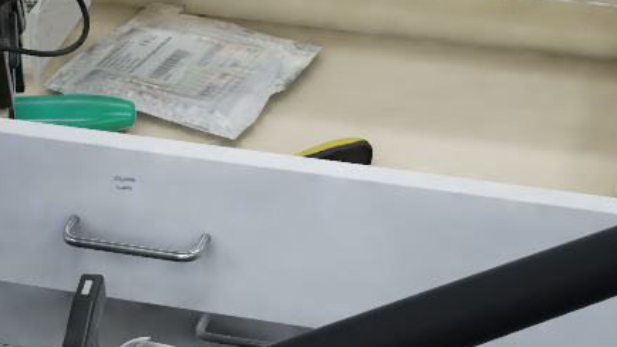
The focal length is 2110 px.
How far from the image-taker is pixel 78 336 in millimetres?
1319

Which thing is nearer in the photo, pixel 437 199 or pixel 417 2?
pixel 437 199

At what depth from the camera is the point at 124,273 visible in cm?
156.6

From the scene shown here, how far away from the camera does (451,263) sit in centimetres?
147.7

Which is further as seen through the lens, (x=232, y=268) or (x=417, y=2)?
(x=417, y=2)

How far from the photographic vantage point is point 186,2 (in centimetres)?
185.4

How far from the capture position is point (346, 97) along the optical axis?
1.736m

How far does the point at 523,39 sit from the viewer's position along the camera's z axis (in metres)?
1.781

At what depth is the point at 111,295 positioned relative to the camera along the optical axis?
1582 mm

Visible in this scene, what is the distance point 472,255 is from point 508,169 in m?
0.189

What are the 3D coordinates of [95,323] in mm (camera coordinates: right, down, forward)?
(-135, 95, 1341)

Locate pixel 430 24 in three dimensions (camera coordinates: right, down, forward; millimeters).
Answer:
(104, -127, 1799)

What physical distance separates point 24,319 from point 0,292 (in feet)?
0.114

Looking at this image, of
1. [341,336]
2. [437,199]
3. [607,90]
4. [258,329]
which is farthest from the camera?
[258,329]

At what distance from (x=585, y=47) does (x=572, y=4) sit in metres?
0.042

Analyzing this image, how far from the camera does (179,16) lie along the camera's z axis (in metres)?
1.834

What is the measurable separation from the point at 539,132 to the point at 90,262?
14.87 inches
